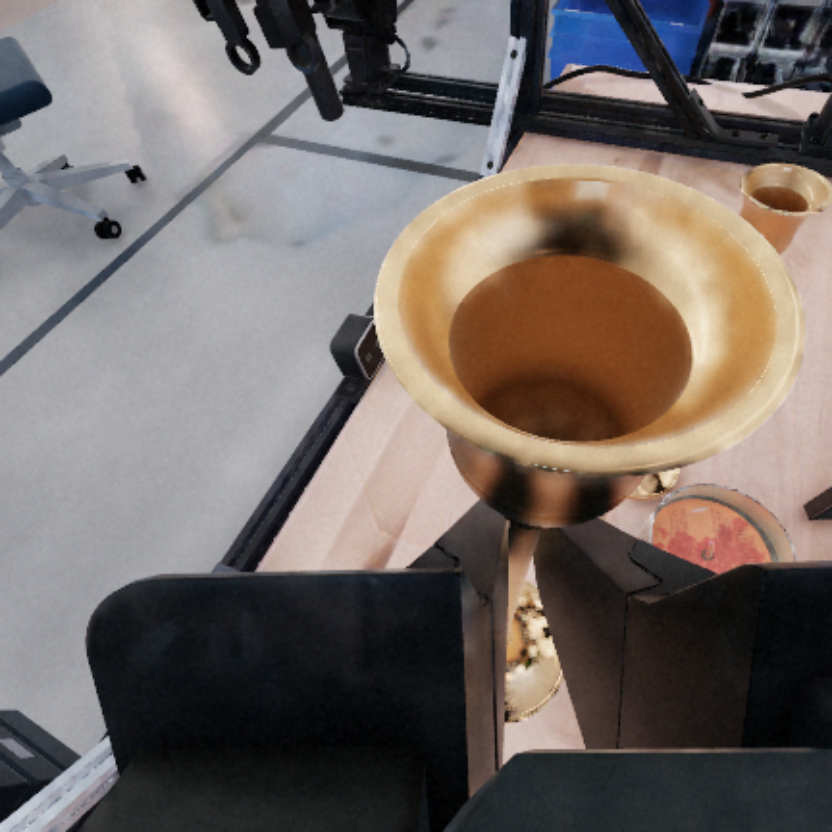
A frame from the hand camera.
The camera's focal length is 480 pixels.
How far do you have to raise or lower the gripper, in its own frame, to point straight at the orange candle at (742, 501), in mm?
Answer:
73 mm down
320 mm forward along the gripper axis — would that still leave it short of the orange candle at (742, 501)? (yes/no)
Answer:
no
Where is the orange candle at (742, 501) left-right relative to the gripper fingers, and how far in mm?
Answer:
152 mm to the right
